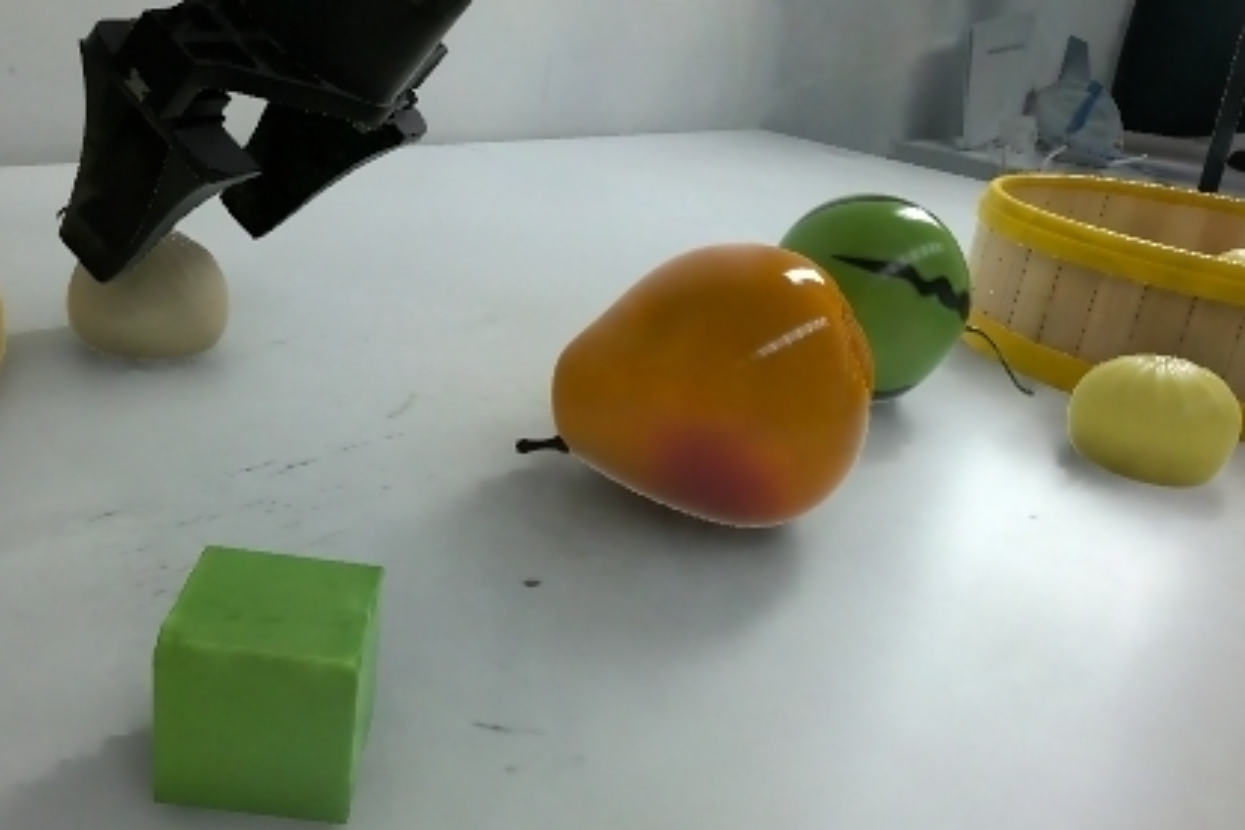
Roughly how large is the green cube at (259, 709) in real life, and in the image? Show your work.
Physical size ≈ 4.6 cm
Opposite edges: (248, 811), (278, 554)
Size in the image = √((278 − 248)² + (811 − 554)²) = 259 px
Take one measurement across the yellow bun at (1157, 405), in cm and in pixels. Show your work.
Physical size ≈ 4.7 cm
Opposite edges: (1138, 482), (1170, 356)
Size in the image = √((1170 − 1138)² + (482 − 356)²) = 130 px
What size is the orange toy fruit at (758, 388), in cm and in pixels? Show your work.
Physical size ≈ 8.2 cm
Opposite edges: (586, 327), (868, 428)
Size in the image = √((868 − 586)² + (428 − 327)²) = 300 px
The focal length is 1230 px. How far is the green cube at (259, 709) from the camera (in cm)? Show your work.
Distance = focal length × physical size ÷ size in the image = 1230 × 4.6 ÷ 259 = 21.8 cm
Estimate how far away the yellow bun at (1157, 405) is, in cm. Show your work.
Distance = focal length × physical size ÷ size in the image = 1230 × 4.7 ÷ 130 = 44.5 cm
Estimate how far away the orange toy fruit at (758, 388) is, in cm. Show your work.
Distance = focal length × physical size ÷ size in the image = 1230 × 8.2 ÷ 300 = 33.6 cm
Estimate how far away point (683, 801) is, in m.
0.236
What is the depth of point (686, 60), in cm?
108.5
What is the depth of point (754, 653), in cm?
29.0
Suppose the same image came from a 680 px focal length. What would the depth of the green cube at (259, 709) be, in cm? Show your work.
Distance = focal length × physical size ÷ size in the image = 680 × 4.6 ÷ 259 = 12.1 cm
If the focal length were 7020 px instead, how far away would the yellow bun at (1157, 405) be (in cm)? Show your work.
Distance = focal length × physical size ÷ size in the image = 7020 × 4.7 ÷ 130 = 253.8 cm
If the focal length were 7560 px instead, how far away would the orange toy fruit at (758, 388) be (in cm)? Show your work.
Distance = focal length × physical size ÷ size in the image = 7560 × 8.2 ÷ 300 = 206.6 cm
